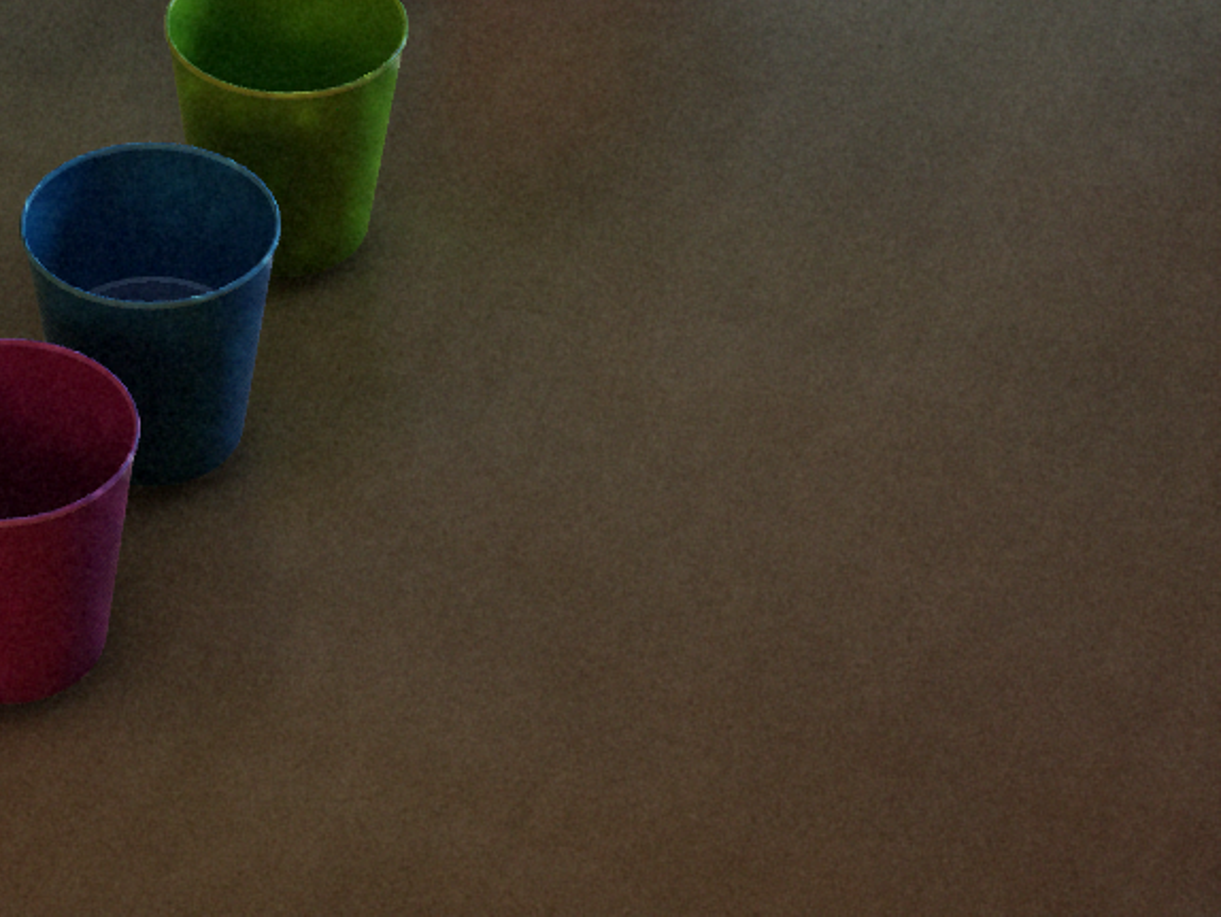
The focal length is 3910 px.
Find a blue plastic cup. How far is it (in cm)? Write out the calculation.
Position in the image: (132, 269)
Opposite edges: (129, 142), (208, 471)
Size in the image = √((208 - 129)² + (471 - 142)²) = 338 px
Physical size ≈ 10.1 cm
Depth = focal length × physical size / size in the image = 3910 × 10.1 / 338 = 116.8 cm
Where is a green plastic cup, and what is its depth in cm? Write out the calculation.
Position in the image: (305, 111)
Opposite edges: (181, 114), (389, 114)
Size in the image = 389 - 181 = 208 px
Physical size ≈ 6.5 cm
Depth = focal length × physical size / size in the image = 3910 × 6.5 / 208 = 122.2 cm
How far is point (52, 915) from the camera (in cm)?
104.0
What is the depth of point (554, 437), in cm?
119.1
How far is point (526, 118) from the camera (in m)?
1.312
